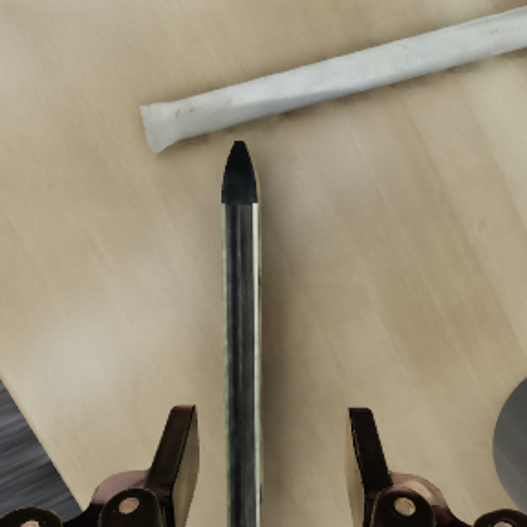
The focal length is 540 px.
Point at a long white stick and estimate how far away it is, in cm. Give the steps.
Location: (494, 33)
Edge pixels: (416, 36), (426, 74)
Span in the image = sqrt((426 - 416)^2 + (74 - 36)^2) = 39 px
True span: about 1.6 cm
Distance from the camera = focal length * true span / span in the image = 540 * 1.6 / 39 = 22.2 cm
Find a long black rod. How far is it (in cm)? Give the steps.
Location: (240, 160)
Edge pixels: (223, 334), (261, 333)
Span in the image = sqrt((261 - 223)^2 + (334 - 333)^2) = 38 px
True span: about 1.5 cm
Distance from the camera = focal length * true span / span in the image = 540 * 1.5 / 38 = 21.3 cm
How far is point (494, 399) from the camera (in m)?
0.271
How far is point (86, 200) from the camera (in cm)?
25.6
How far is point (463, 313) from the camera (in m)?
0.265
